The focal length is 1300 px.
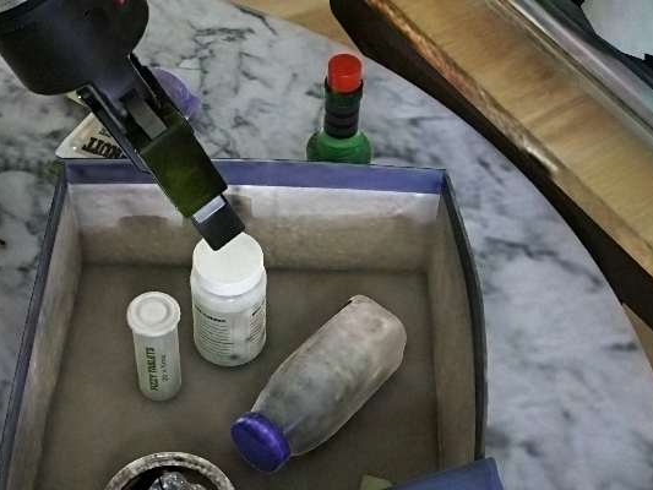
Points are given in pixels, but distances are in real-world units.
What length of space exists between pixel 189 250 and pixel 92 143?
0.14 metres

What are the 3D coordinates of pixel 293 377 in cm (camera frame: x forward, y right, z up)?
(84.8, -2.2, -8.6)

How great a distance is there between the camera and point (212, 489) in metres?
0.82

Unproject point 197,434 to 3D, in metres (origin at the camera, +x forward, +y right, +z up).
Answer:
(0.895, -0.088, -0.130)

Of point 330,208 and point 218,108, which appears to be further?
point 218,108

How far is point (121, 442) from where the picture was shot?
88.9cm

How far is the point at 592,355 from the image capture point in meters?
0.95

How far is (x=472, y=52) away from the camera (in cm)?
108.4

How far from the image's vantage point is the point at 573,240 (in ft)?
3.36

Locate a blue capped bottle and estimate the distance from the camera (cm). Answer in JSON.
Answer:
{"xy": [360, 353], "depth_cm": 86.3}

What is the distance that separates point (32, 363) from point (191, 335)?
148mm

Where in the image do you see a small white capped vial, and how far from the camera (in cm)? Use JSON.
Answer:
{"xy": [153, 384], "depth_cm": 89.4}

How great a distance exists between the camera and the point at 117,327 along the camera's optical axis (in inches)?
37.35

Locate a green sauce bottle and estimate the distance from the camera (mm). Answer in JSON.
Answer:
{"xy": [341, 120], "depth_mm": 902}

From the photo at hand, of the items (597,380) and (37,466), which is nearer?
(37,466)

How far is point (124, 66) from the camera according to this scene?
621 millimetres

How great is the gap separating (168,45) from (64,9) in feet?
1.82

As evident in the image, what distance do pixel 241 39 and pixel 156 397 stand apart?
1.251 ft

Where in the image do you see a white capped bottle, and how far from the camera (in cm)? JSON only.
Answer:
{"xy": [234, 331], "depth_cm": 89.7}

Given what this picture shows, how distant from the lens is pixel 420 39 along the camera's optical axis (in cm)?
110.7

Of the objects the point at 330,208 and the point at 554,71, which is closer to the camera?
the point at 330,208
